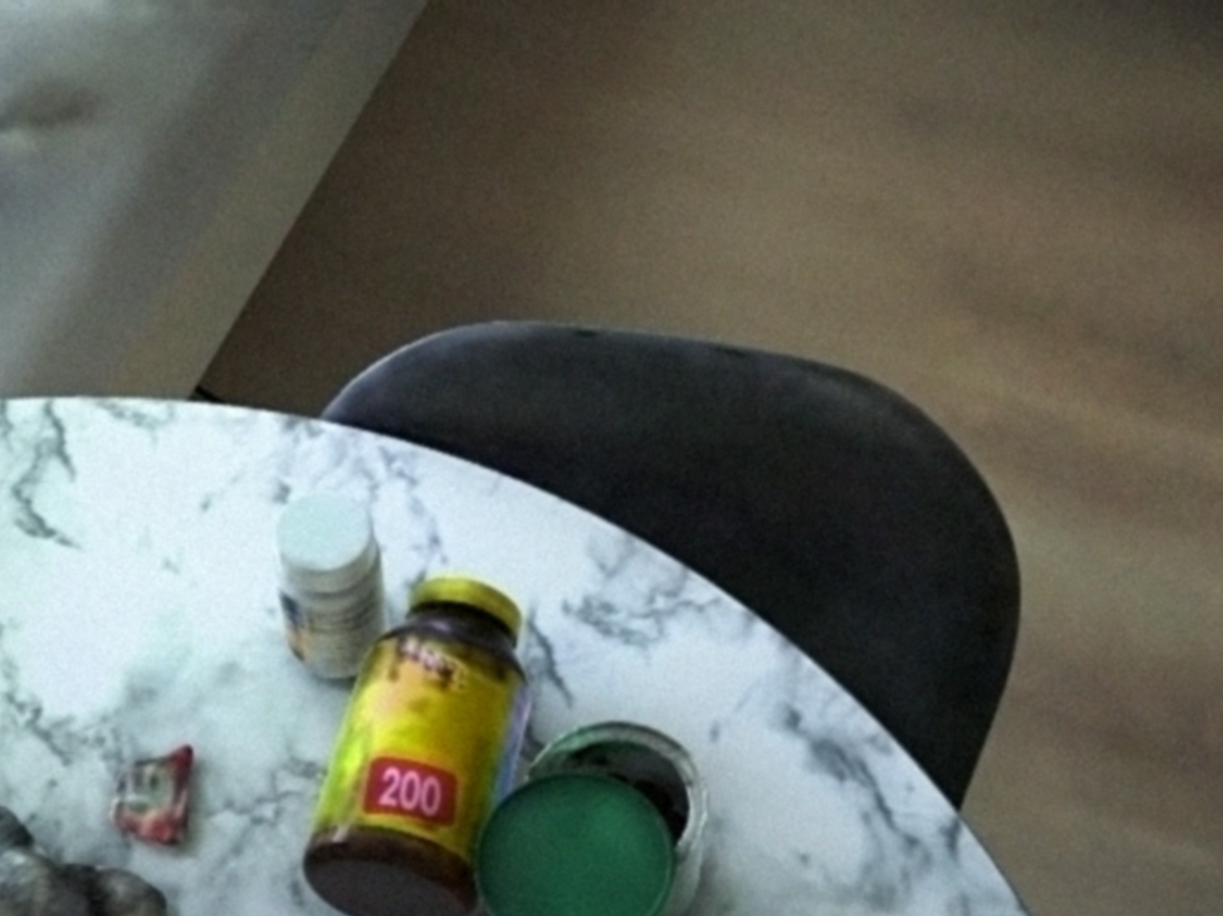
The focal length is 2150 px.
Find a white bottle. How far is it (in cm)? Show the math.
Position in the image: (320, 574)
Edge pixels: (278, 593), (382, 575)
Size in pixels = sqrt((382 - 278)^2 + (593 - 575)^2) = 106 px
Physical size: about 5.0 cm
Distance = focal length * physical size / size in pixels = 2150 * 5.0 / 106 = 101.4 cm
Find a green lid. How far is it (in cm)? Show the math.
Position in the image: (548, 862)
Edge pixels: (473, 864), (675, 864)
Size in pixels = 675 - 473 = 202 px
Physical size: about 8.9 cm
Distance = focal length * physical size / size in pixels = 2150 * 8.9 / 202 = 94.7 cm
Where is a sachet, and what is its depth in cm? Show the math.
Position in the image: (141, 788)
Edge pixels: (112, 791), (187, 796)
Size in pixels = sqrt((187 - 112)^2 + (796 - 791)^2) = 75 px
Physical size: about 3.6 cm
Distance = focal length * physical size / size in pixels = 2150 * 3.6 / 75 = 103.2 cm
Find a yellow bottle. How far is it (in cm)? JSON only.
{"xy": [417, 729], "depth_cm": 96.8}
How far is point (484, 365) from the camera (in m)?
1.144
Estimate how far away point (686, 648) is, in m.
1.092
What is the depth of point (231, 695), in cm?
106.7
